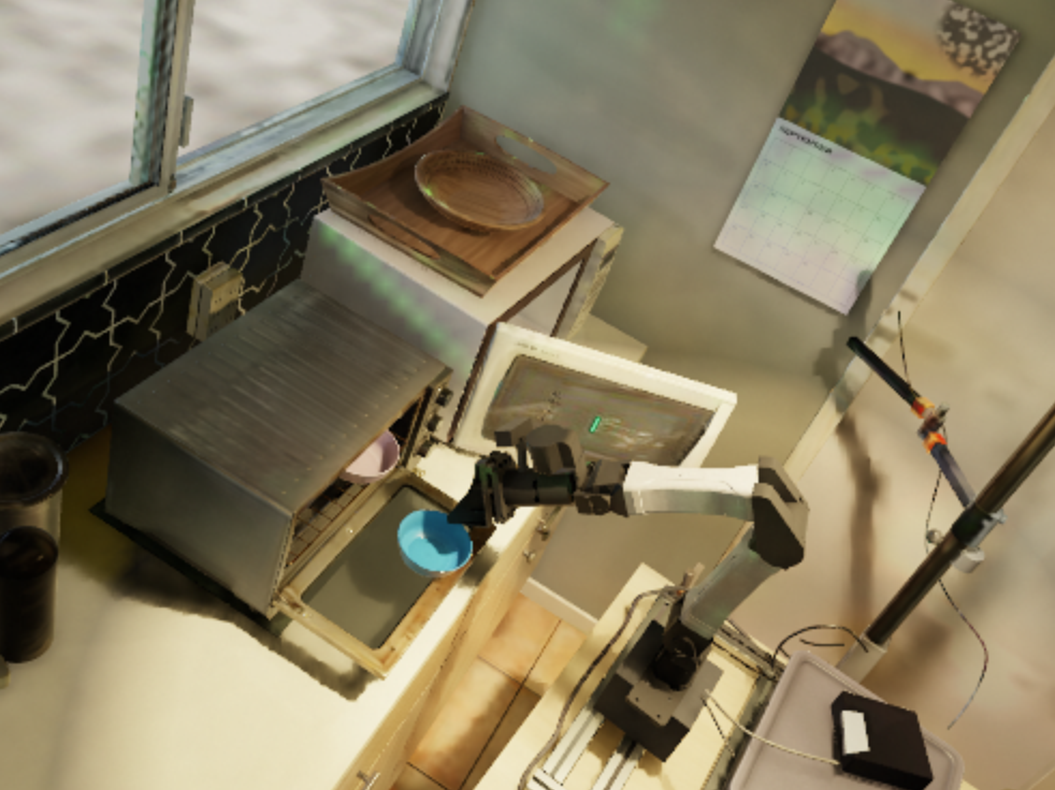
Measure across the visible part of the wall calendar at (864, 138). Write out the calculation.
True span ≈ 30.4 cm
Endpoints: (786, 98), (934, 175)
Apparent span = sqrt((934 - 786)^2 + (175 - 98)^2) = 167 px
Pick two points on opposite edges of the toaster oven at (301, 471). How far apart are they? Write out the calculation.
True span ≈ 47.6 cm
Endpoints: (217, 597), (393, 335)
Apparent span = sqrt((393 - 217)^2 + (597 - 335)^2) = 316 px
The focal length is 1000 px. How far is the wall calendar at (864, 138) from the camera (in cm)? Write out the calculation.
Distance from the camera = focal length * true span / apparent span = 1000 * 30.4 / 167 = 182.0 cm
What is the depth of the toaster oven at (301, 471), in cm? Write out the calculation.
Distance from the camera = focal length * true span / apparent span = 1000 * 47.6 / 316 = 150.6 cm
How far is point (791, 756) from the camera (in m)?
1.482
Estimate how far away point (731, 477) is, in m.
1.362
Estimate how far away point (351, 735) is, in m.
1.351
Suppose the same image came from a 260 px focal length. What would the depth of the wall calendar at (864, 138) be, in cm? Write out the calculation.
Distance from the camera = focal length * true span / apparent span = 260 * 30.4 / 167 = 47.3 cm
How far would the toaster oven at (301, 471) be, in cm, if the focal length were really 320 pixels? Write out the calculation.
Distance from the camera = focal length * true span / apparent span = 320 * 47.6 / 316 = 48.2 cm
